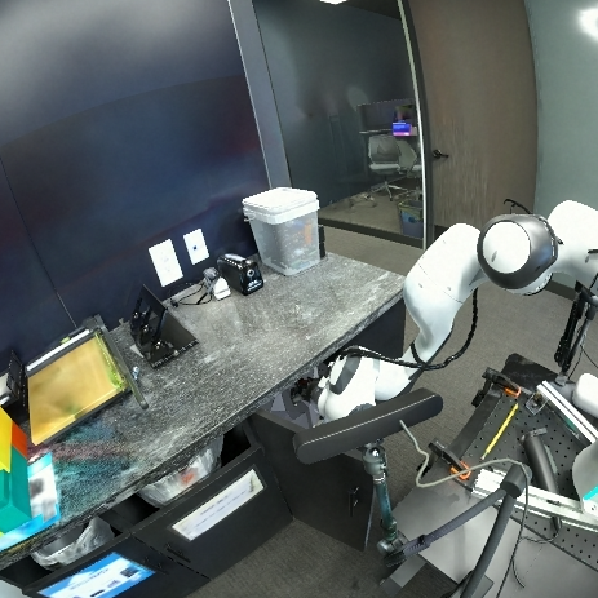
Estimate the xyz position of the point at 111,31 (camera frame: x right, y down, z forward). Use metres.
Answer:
(-0.553, -0.855, 0.645)

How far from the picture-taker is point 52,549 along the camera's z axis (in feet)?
1.72

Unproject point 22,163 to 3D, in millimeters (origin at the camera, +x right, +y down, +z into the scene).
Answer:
(-777, -412, 629)

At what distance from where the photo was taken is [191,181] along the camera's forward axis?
1.03 meters

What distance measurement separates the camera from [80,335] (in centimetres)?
85.1

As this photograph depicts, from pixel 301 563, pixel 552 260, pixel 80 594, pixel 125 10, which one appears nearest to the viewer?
pixel 552 260

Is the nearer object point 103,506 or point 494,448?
point 103,506

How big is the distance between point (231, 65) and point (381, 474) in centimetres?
128.4

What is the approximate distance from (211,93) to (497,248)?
104.6cm

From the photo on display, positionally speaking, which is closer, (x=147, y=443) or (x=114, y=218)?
(x=147, y=443)

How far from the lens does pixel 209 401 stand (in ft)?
2.20

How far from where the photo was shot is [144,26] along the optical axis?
27.67 inches

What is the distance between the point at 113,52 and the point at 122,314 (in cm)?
89.4

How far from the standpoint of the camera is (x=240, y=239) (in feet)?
4.10

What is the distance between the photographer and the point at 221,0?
0.82m

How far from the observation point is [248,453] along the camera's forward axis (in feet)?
2.41

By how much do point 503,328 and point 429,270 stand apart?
1877mm
